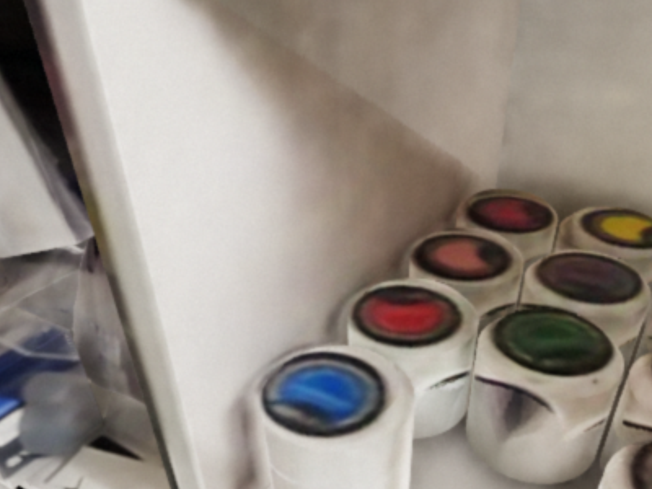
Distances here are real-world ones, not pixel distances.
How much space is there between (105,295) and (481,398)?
0.508 ft

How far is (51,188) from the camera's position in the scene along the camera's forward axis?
216 mm

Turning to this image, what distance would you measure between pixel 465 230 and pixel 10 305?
169 mm

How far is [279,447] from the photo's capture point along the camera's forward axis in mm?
128

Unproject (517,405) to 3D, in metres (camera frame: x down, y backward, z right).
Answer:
(0.040, -0.138, 0.047)

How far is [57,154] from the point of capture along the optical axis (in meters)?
0.22

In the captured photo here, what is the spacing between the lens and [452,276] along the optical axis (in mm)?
182

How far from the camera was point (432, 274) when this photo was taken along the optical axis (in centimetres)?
18.5

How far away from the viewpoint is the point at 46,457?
0.689 ft

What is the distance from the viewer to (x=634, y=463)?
0.358 ft

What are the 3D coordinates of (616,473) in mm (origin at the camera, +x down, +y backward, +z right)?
(46, -109, 58)

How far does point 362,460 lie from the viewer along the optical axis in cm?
12.3

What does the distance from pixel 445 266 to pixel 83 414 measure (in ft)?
0.47

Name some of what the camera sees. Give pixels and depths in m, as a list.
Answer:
- paint jar [331,393]: 0.133 m
